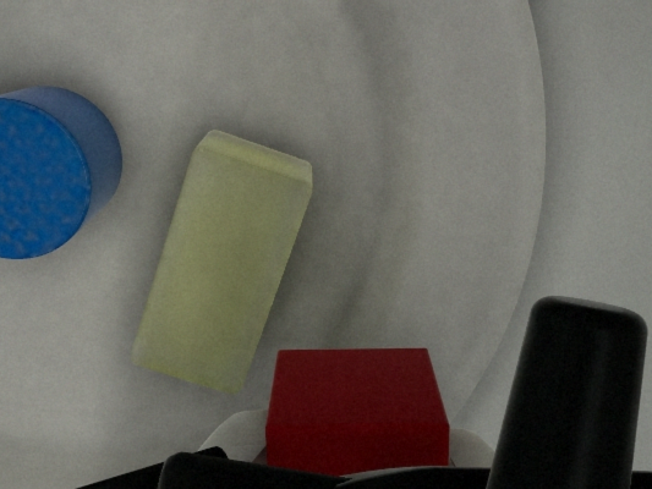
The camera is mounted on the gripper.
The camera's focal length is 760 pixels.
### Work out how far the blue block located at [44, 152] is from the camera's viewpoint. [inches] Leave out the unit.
4.6

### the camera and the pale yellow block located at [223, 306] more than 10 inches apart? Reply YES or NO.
NO

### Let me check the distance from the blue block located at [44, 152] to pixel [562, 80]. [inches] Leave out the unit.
3.6

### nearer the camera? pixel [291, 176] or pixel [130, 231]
pixel [291, 176]

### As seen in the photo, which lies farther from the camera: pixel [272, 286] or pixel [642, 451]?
pixel [642, 451]

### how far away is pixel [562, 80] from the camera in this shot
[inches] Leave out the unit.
5.4

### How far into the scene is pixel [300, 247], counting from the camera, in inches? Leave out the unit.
5.7

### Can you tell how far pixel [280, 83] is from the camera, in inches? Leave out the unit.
5.3

